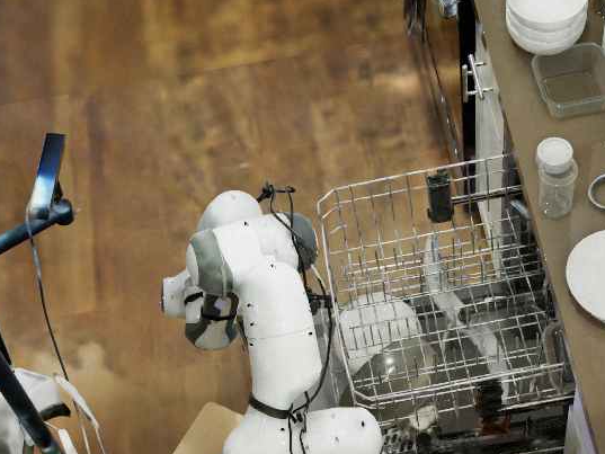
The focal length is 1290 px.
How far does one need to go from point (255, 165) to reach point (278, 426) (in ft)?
5.990

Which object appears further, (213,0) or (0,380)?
(213,0)

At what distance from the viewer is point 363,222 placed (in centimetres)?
360.4

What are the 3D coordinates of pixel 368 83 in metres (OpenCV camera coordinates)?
(0.200, -0.431, 3.880)

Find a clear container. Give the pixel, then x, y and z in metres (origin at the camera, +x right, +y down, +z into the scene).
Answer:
(558, 76), at (0.523, -0.309, 2.633)

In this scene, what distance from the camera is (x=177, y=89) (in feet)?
12.972

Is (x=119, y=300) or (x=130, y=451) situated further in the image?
(x=119, y=300)

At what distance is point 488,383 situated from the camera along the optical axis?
96.70 inches

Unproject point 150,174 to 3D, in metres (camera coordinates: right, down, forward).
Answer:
(-0.446, -0.155, 3.784)

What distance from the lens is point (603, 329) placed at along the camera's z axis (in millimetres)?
2314

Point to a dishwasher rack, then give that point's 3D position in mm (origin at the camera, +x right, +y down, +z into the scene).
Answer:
(439, 287), at (299, 132, 2798)

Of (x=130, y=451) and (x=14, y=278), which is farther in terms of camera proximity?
(x=14, y=278)

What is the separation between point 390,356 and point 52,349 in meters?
1.105

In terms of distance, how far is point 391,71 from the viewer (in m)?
3.897

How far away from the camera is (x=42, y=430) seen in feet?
6.336

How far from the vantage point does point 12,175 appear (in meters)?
3.841

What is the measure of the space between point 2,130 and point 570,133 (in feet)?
6.576

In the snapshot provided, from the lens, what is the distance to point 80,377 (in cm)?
343.1

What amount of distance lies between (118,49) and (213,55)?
310 mm
